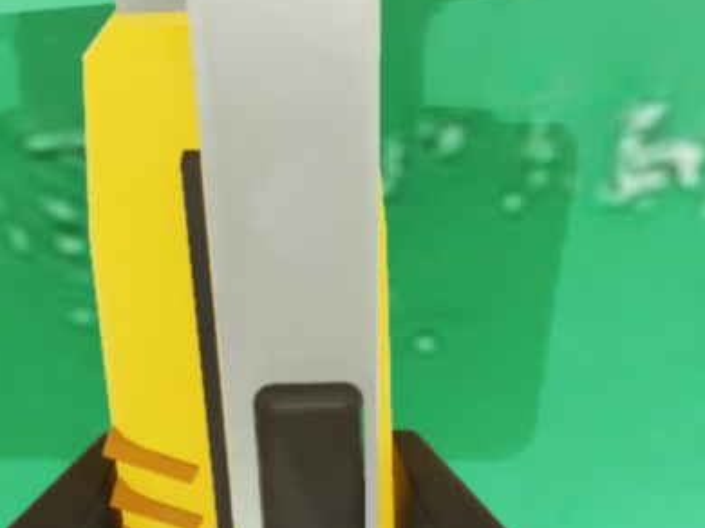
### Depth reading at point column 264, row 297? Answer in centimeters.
8.0

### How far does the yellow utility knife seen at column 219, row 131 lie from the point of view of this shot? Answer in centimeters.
7.2

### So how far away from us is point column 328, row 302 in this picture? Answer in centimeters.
8.1

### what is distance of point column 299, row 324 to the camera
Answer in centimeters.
8.2

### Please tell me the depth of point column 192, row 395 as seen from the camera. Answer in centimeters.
8.7

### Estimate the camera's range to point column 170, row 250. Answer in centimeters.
7.9

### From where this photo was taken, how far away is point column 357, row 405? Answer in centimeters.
8.3

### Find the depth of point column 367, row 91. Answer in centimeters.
7.1

